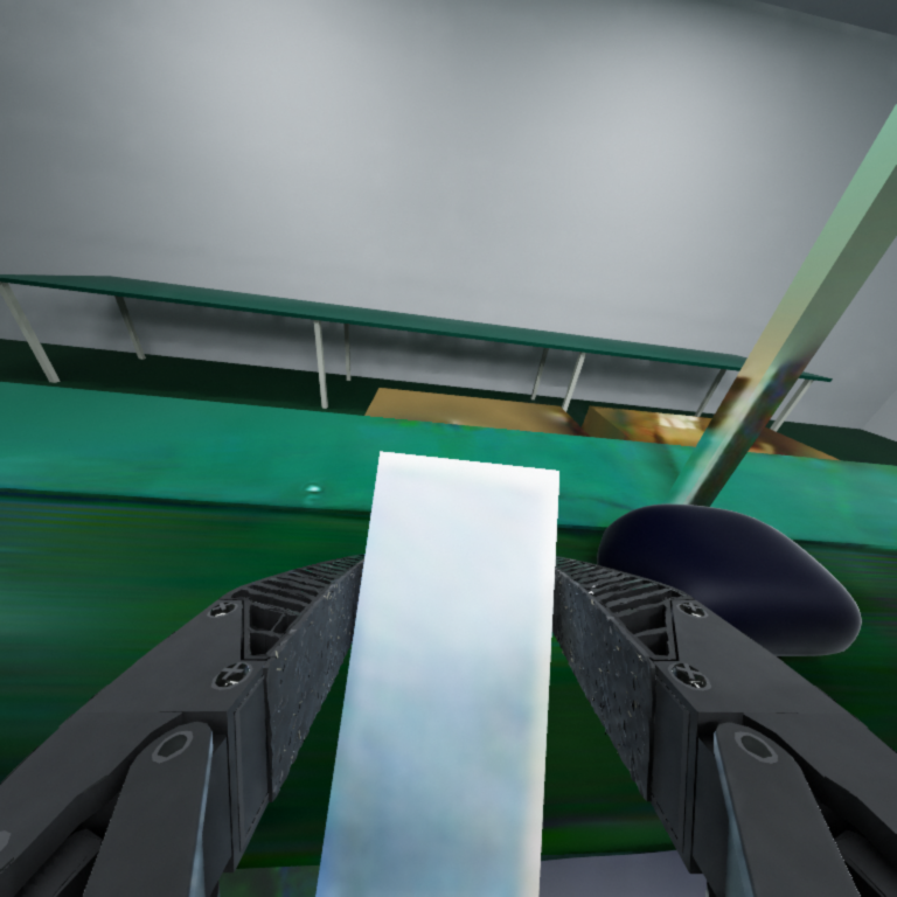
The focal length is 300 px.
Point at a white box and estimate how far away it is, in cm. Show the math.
Position in the image: (407, 767)
Endpoints: (348, 673), (548, 695)
Span in the image = √((548 − 348)² + (695 − 673)²) = 201 px
Real span ≈ 6.0 cm
Depth = focal length × real span / span in the image = 300 × 6.0 / 201 = 9.0 cm
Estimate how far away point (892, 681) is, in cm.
35.1
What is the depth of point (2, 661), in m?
0.269
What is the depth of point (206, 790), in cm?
3.6
